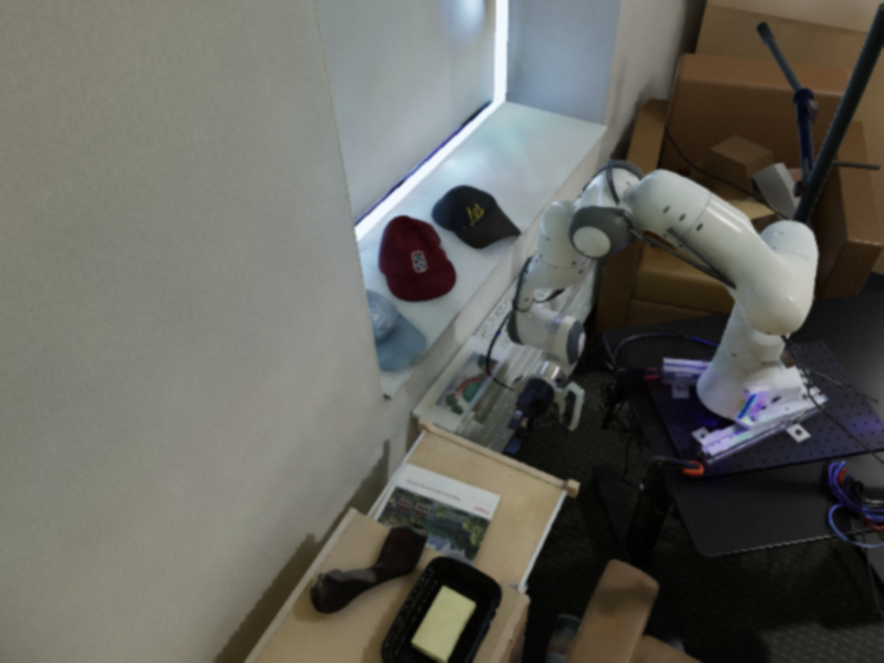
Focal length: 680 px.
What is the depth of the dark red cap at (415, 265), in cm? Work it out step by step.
Real size ≈ 23.8 cm
Opposite edges: (393, 218), (431, 299)
Size in pixels = sqrt((431 - 393)^2 + (299 - 218)^2) = 89 px
Distance from the camera = focal length * real size / size in pixels = 680 * 23.8 / 89 = 181.8 cm
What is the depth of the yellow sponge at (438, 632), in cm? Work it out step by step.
Real size ≈ 11.7 cm
Opposite edges: (426, 655), (460, 595)
Size in pixels = sqrt((460 - 426)^2 + (655 - 595)^2) = 69 px
Distance from the camera = focal length * real size / size in pixels = 680 * 11.7 / 69 = 115.3 cm
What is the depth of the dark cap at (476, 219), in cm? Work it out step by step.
Real size ≈ 15.2 cm
Opposite edges: (458, 238), (495, 201)
Size in pixels = sqrt((495 - 458)^2 + (238 - 201)^2) = 52 px
Distance from the camera = focal length * real size / size in pixels = 680 * 15.2 / 52 = 198.8 cm
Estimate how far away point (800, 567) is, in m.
2.026
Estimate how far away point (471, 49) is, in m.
2.107
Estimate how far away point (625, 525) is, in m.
2.048
